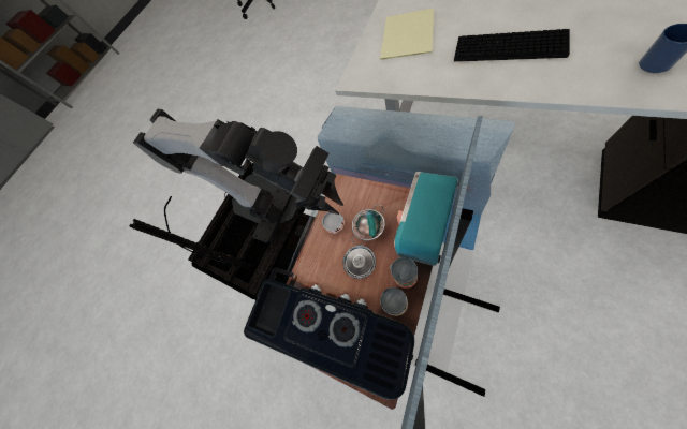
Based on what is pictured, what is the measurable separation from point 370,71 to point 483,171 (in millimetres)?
658

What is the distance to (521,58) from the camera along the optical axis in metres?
0.907

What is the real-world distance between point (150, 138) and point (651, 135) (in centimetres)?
166.4

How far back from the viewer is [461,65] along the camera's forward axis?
0.973 metres

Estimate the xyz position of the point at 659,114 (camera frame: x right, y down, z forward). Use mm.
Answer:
(900, -286, 731)

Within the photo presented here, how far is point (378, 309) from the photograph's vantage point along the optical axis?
0.699m

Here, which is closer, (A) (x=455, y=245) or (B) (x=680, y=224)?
(A) (x=455, y=245)

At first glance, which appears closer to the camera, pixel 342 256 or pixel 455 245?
pixel 455 245

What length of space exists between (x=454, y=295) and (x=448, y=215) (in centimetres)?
86.4

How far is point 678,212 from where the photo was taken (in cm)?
106.8

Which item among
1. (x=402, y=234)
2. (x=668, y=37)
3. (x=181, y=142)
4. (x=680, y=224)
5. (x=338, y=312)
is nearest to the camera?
(x=181, y=142)

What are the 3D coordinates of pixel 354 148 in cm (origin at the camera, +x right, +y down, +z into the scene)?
(3.9, -23.0, 89.6)

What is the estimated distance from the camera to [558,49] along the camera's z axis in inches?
33.98

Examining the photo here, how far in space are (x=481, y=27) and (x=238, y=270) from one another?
133.9cm

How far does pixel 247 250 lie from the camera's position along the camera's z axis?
940mm

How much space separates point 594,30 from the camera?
881 millimetres

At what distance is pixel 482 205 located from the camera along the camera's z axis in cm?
90.3
